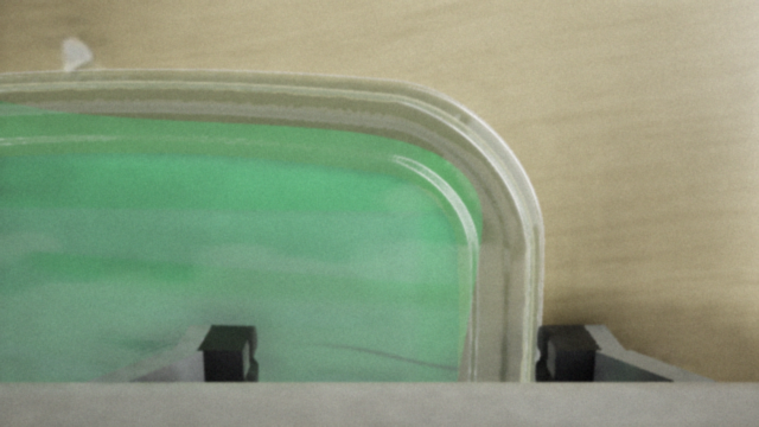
### Seen from my wrist camera, is the point at 11,17 above or below my line, and how far? (in centimetres) Reply in plain English.
About 7.6 cm up.

### What forward distance along the gripper's axis separates the fingertips from the point at 209,12? (in centimetres) Reply in plain English.
The point at 209,12 is 1.3 cm ahead.

### Would moving the gripper 0.8 cm in its pointing direction leave it still before the point at 11,17? Write 1 for yes and 0 for no.
1

### Distance from the end of the fingers to the point at 155,6, please. (in centimetres) Reply in plain English.
The point at 155,6 is 9.7 cm away.

### teleop check: sideways distance from claw to the point at 11,17? (in centimetres) Reply in plain English.
About 9.1 cm left.

### Does the ray from the fingers go within 3.6 cm of the point at 209,12? Write 1 for yes and 0 for no.
0

